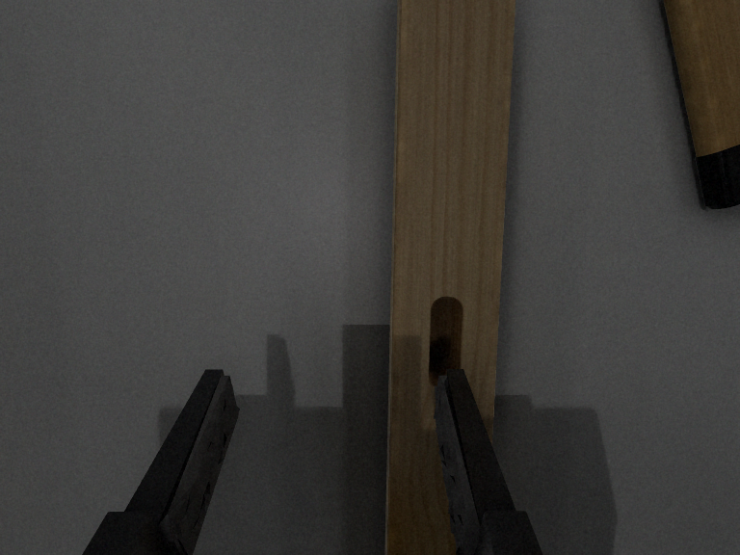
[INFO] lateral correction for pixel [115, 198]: Left
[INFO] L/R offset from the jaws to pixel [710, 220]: Right: 13.1 cm
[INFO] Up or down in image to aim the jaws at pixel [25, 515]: Down
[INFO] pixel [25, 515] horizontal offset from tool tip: Left: 12.5 cm
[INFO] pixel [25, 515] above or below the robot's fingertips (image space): Below
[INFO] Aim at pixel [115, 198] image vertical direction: Up
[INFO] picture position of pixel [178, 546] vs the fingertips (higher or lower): Lower
